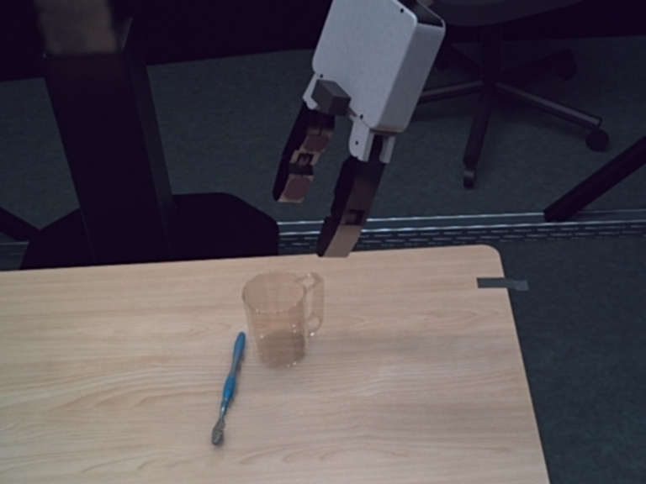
| the clear cup seen at column 282, row 307 to the point at column 553, row 7 straight line | 1.4 m. |
| distance camera to the point at column 159, row 364 | 1.3 m. |
| the point at column 604, row 79 depth estimate | 2.9 m. |
| the clear cup seen at column 282, row 307 camera depth | 1.3 m. |
| the point at column 166, row 268 depth value | 1.4 m. |
| 3D dist the point at column 159, row 364 to the point at column 604, row 79 | 2.0 m. |
